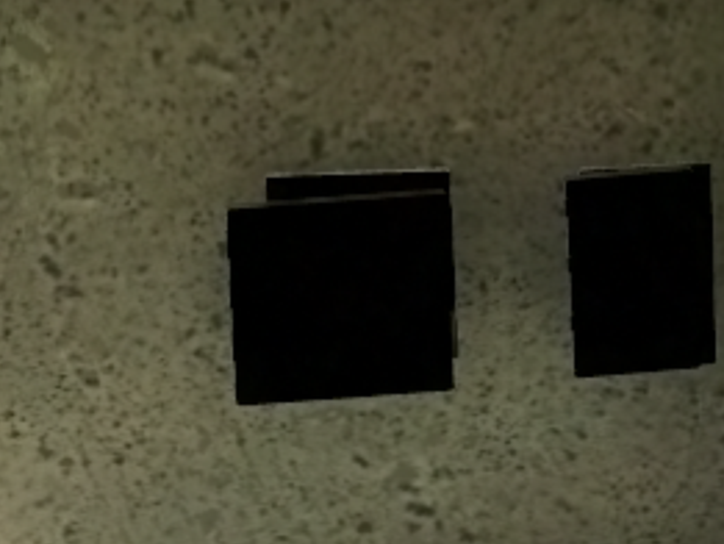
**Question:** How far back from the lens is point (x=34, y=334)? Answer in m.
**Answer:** 3.34 m

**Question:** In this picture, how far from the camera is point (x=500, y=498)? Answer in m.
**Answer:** 3.39 m

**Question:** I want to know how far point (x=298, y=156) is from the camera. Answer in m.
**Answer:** 3.32 m

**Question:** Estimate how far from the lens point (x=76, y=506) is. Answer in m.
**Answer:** 3.37 m

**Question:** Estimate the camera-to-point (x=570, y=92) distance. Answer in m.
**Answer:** 3.32 m

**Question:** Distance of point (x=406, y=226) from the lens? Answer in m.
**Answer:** 3.32 m

